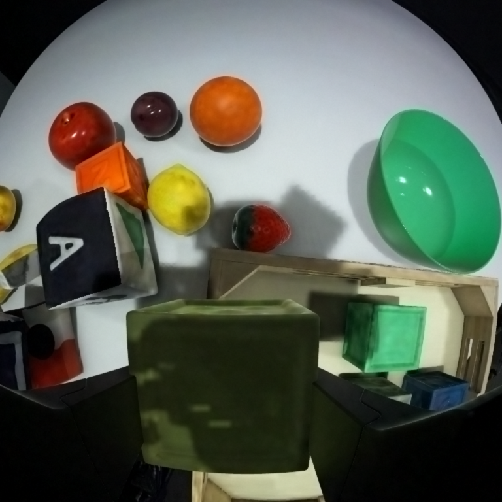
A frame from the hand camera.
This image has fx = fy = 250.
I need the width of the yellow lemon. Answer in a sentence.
I'd estimate 51 mm.
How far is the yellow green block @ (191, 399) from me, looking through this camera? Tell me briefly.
About 63 mm.
